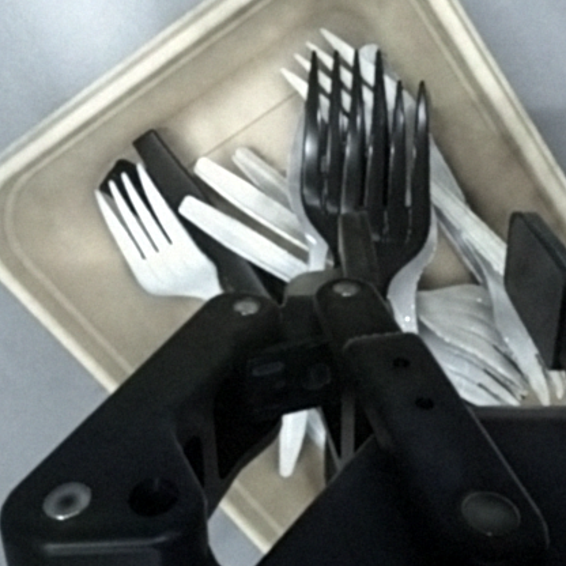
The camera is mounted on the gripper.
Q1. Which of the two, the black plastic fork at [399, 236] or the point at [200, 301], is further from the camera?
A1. The point at [200, 301] is the more distant one.

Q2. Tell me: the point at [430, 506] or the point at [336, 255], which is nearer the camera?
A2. The point at [430, 506] is nearer.

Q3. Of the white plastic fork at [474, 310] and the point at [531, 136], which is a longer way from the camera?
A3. It would be the white plastic fork at [474, 310].

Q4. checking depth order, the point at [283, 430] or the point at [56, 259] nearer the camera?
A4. I'd say the point at [56, 259].

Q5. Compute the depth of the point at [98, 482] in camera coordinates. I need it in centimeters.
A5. Looks like 8.7 cm.

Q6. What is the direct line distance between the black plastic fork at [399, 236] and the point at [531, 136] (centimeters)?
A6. Around 4.9 cm.

